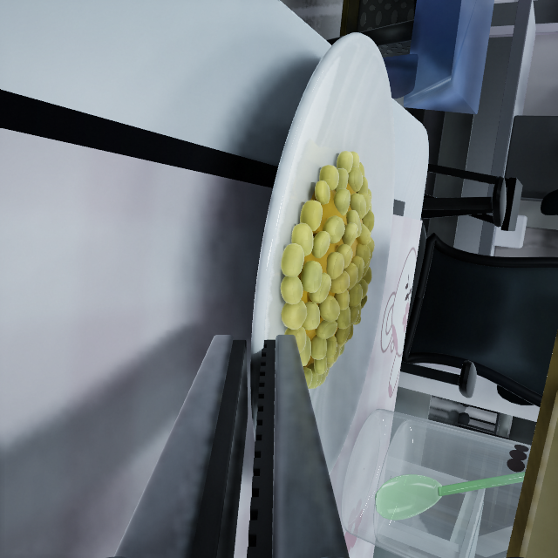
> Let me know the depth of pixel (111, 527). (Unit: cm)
12.5 cm.
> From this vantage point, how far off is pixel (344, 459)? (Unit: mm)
286 mm.
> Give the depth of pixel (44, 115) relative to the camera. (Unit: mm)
92 mm.
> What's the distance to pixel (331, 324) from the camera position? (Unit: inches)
6.6 in.
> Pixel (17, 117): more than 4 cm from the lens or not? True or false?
True.
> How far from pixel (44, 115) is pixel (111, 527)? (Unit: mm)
95 mm.
